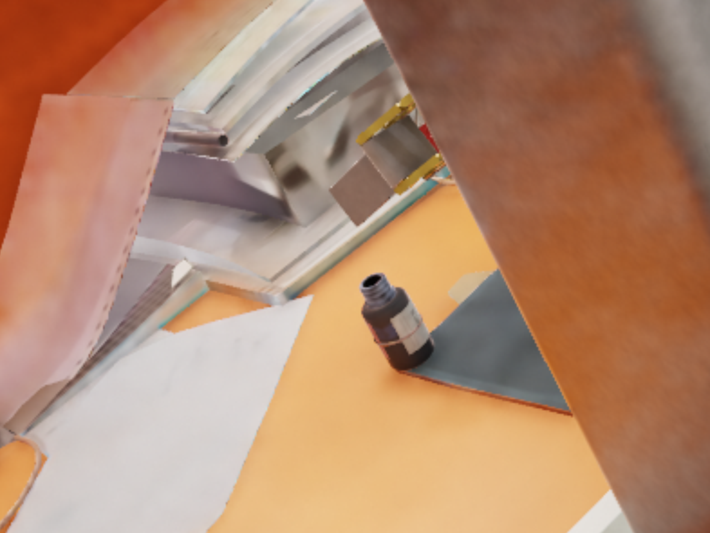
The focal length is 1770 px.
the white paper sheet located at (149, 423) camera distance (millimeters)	981
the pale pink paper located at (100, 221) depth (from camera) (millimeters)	1125
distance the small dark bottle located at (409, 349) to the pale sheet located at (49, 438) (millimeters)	252
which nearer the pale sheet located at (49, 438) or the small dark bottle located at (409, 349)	small dark bottle
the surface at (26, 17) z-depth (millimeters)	1280
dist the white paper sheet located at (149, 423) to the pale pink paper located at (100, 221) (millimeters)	191
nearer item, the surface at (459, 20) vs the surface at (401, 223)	surface at (459, 20)
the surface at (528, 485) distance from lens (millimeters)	772
